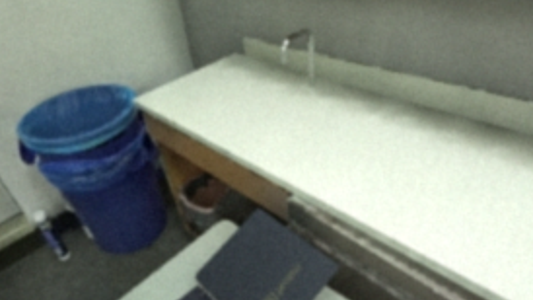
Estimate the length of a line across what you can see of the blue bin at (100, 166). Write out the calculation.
True size: about 92.3 cm
Edge pixels: (65, 91), (124, 252)
Apparent size = sqrt((124 - 65)^2 + (252 - 91)^2) = 171 px
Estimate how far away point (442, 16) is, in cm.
116.5
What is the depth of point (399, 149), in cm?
116.4
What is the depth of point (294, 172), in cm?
114.2
